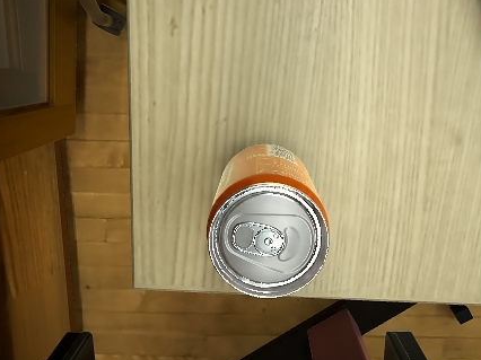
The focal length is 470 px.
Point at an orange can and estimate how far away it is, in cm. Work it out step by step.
Pixel: (270, 260)
Opposite edges: (207, 221), (328, 221)
Apparent size = 328 − 207 = 121 px
Actual size ≈ 5.3 cm
Distance from the camera = focal length × actual size ÷ apparent size = 470 × 5.3 ÷ 121 = 20.6 cm
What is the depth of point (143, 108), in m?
0.299
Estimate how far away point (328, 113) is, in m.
0.300
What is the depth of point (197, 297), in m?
1.106
